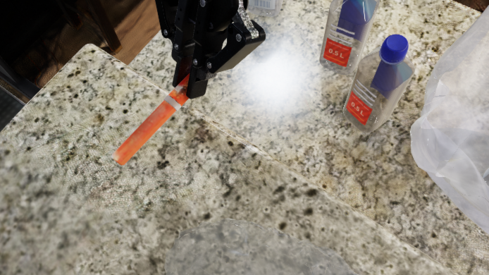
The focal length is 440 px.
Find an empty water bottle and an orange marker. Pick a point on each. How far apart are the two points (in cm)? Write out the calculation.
Empty water bottle: at (355, 20), depth ≈ 61.3 cm
Orange marker: at (130, 143), depth ≈ 44.6 cm
Offset across the image ≈ 32.9 cm
Depth offset = 61.3 - 44.6 = 16.7 cm
Distance = sqrt(offset across the image^2 + depth offset^2) = sqrt(32.9^2 + 16.7^2) = 36.9 cm
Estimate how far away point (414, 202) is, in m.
0.64
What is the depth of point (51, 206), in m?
0.57
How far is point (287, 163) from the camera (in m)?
0.68
